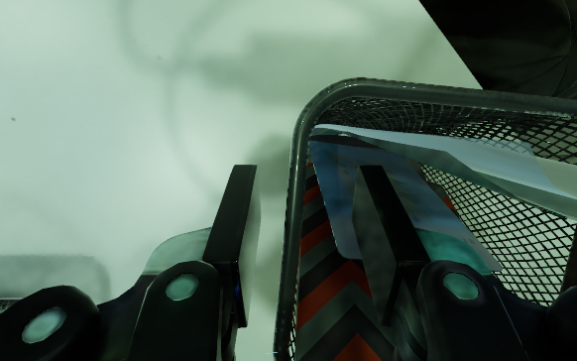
Is the translucent plastic packet seen at (500, 170) farther from the camera than the mesh basket seen at (444, 103), or is it the other way around?

mesh basket

How far would I have to move to get from the mesh basket seen at (444, 103) to the translucent plastic packet seen at (500, 170) in a straight line (millimeters)? Just the number.

43

How far back from the lens is the spot at pixel (345, 81) (millimeters)? Just the number.

73

is the spot at pixel (375, 208) more distant from the lens than the spot at pixel (220, 68)
Yes or no?

no

Distance, the spot at pixel (58, 138) to the spot at pixel (455, 126) (millimeters)? Just the number.

218

Please report the distance between the lens and the spot at pixel (58, 138). Answer in millimeters. Just the number.

174

